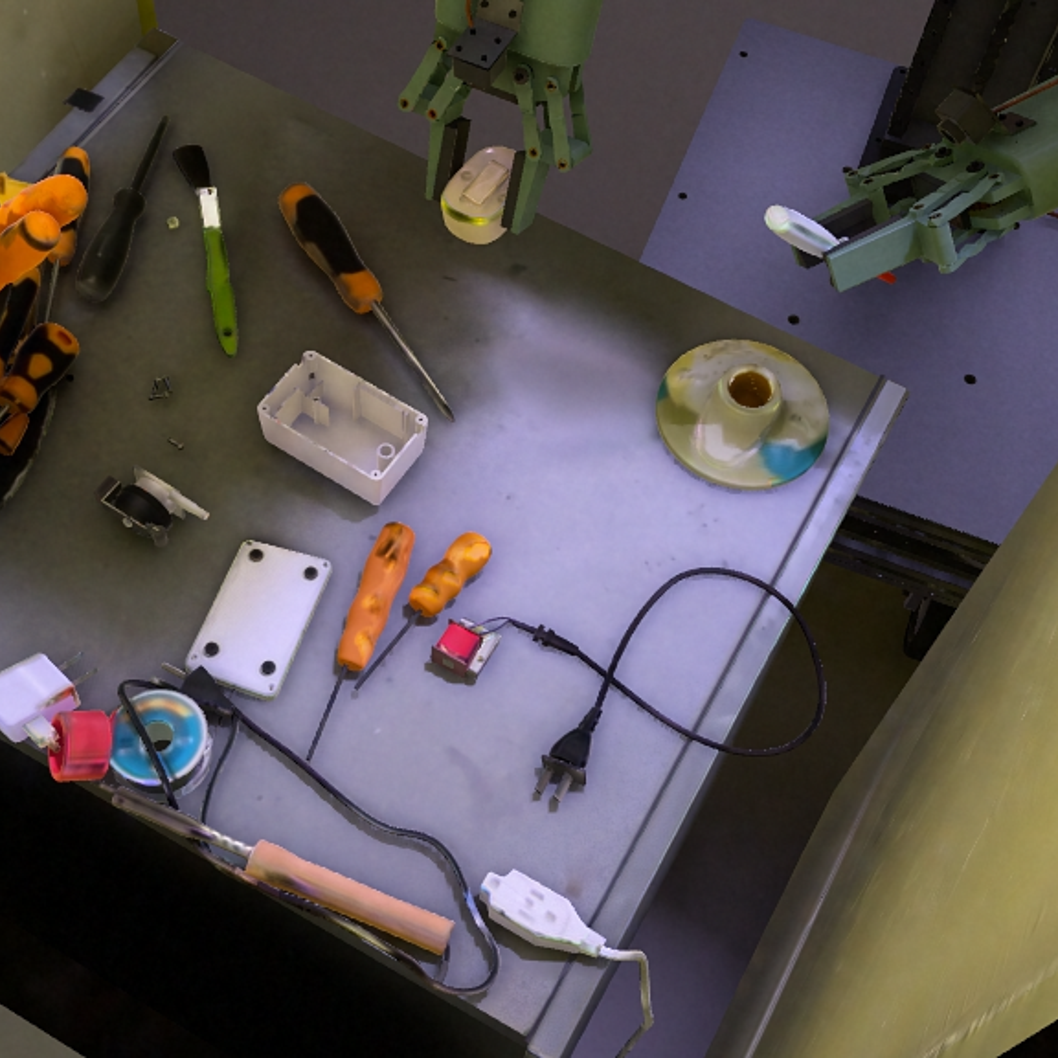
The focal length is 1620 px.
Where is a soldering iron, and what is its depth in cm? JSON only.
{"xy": [439, 928], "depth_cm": 86.2}
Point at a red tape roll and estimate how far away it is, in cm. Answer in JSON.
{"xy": [87, 739], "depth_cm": 87.8}
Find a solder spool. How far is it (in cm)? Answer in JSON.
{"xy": [175, 715], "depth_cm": 90.0}
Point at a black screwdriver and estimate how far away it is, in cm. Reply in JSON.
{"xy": [101, 276], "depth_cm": 105.4}
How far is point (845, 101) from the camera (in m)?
1.815
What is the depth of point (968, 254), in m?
0.898
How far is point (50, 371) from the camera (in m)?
1.010
